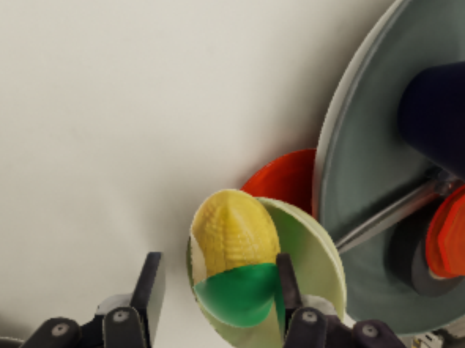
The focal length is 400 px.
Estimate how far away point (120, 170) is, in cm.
19.8
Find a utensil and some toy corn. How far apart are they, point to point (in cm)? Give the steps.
Utensil: pixel (426, 196), depth ≈ 25.4 cm
Toy corn: pixel (241, 248), depth ≈ 15.8 cm
Difference across the image ≈ 12.3 cm
Depth difference = 25.4 − 15.8 = 9.6 cm
Straight-line distance = √(difference across the image² + depth difference²) = √(12.3² + 9.6²) = 15.6 cm
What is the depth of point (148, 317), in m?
0.14
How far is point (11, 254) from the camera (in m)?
0.19
